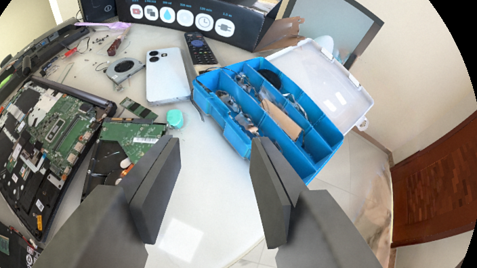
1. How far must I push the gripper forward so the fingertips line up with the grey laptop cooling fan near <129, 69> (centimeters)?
28 cm
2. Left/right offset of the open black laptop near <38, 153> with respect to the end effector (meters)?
0.30 m to the left
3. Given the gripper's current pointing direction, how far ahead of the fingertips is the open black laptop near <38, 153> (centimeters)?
11 cm
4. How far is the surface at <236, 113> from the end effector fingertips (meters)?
0.22 m
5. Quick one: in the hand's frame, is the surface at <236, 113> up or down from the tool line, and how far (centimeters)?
3 cm down
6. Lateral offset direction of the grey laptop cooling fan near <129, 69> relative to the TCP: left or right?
Left
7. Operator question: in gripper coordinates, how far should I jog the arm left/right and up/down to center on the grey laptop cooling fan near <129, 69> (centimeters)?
18 cm to the left; 6 cm up
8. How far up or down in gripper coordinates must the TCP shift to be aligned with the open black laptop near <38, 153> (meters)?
0.05 m down
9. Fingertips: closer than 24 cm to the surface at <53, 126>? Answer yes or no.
No
